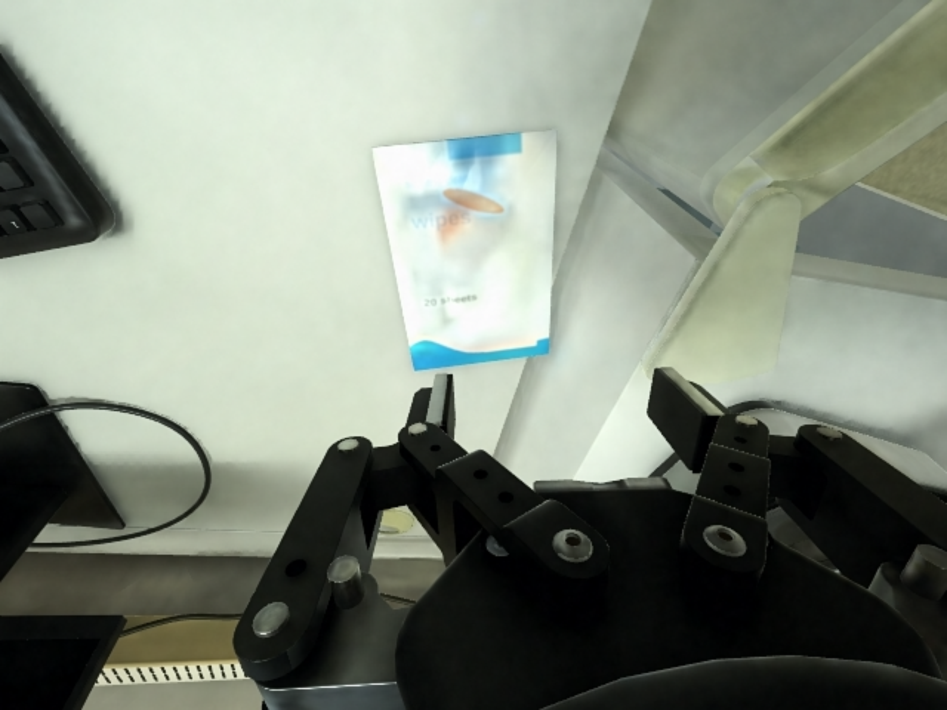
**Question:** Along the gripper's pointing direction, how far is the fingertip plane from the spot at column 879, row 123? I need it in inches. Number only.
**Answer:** 1.9

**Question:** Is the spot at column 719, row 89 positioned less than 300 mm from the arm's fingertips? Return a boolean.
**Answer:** true

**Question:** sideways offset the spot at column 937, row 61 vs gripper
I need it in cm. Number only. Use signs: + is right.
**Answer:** 16.2

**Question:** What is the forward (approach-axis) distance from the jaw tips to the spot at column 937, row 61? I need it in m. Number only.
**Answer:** 0.052

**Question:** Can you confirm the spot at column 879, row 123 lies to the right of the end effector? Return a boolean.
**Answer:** true

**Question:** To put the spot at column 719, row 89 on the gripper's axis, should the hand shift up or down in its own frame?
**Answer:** up

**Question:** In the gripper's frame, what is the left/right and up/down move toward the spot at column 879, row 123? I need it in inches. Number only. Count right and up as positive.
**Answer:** [5.7, 3.9]

